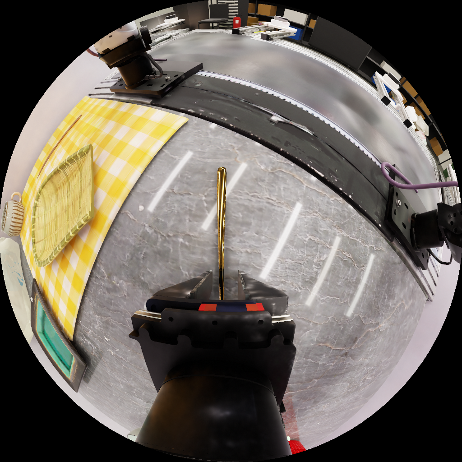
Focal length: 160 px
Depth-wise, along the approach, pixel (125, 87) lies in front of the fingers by 0.7 centimeters.
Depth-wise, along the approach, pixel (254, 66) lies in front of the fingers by 3.4 centimeters.
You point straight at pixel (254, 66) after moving 5.8 centimeters right and 41.7 centimeters up.
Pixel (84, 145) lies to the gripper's left.
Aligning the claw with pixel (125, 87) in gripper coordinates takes 21.2 centimeters left and 35.3 centimeters up.
